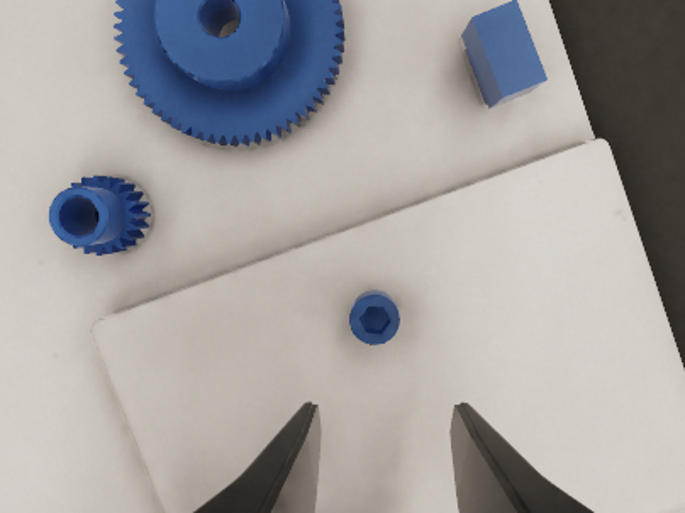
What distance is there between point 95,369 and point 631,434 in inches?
6.16

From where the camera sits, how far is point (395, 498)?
16.4 centimetres

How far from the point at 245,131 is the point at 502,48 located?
0.07 meters

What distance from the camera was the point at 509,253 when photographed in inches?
6.12

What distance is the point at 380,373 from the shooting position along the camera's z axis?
6.32 inches

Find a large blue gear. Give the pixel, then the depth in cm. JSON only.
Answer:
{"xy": [175, 0], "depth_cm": 14.8}

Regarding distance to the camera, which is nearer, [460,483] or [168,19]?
[460,483]

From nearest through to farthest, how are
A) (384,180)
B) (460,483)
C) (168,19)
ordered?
1. (460,483)
2. (168,19)
3. (384,180)

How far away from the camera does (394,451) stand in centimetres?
16.2

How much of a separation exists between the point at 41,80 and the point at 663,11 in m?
0.18

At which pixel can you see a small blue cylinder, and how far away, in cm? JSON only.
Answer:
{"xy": [372, 312], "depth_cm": 14.9}

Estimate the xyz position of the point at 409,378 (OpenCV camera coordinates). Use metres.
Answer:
(0.019, 0.034, 0.160)

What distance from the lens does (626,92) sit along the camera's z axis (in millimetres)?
168

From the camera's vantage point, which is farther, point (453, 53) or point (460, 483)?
point (453, 53)

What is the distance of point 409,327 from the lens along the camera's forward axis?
15.9 cm

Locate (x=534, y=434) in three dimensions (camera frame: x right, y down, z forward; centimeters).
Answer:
(5.4, 4.9, 16.0)

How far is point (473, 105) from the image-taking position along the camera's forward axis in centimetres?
16.5

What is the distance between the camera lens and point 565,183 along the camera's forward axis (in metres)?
0.15

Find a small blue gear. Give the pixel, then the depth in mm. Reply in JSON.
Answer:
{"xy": [75, 217], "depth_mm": 162}

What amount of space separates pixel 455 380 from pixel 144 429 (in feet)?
0.29
